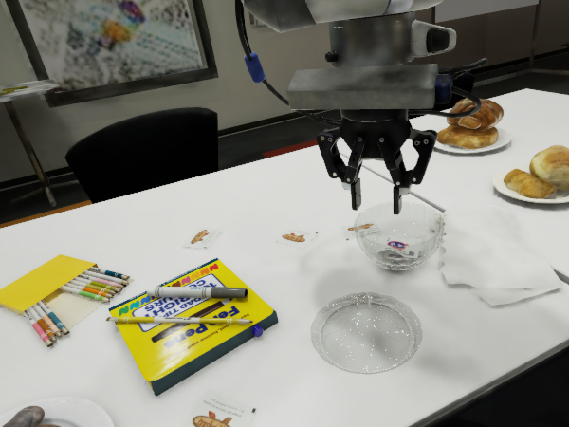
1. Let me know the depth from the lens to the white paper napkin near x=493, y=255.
approximately 56.2 cm
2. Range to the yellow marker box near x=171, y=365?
approximately 46.0 cm
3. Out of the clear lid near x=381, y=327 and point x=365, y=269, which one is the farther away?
point x=365, y=269
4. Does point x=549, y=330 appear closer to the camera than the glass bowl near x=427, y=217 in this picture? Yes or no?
yes
